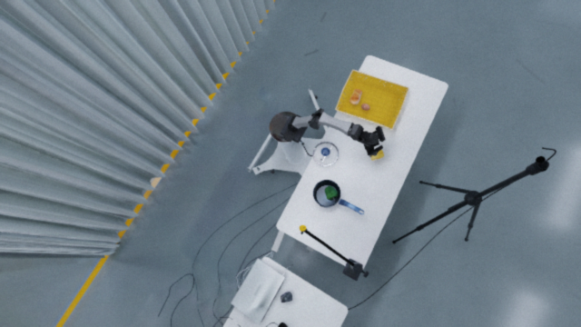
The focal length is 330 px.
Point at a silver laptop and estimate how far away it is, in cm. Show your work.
Position in the image: (254, 284)
Edge pixels: (244, 314), (272, 268)
Size in the image = √((272 - 244)² + (314 - 268)²) = 54 px
Actual size ≈ 30.8 cm
Distance = focal length × actual size / size in the image = 330 × 30.8 / 54 = 188.2 cm
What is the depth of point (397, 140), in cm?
218.5
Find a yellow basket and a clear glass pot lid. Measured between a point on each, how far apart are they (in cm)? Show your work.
Yellow basket: at (388, 105), depth ≈ 224.9 cm
Clear glass pot lid: at (329, 153), depth ≈ 216.4 cm
Offset across the image ≈ 52.4 cm
Depth offset = 224.9 - 216.4 = 8.5 cm
Straight-line distance = √(offset across the image² + depth offset²) = √(52.4² + 8.5²) = 53.1 cm
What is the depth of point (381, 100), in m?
2.27
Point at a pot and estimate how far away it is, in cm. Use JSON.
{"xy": [318, 193], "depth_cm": 215.2}
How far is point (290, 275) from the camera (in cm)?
203.2
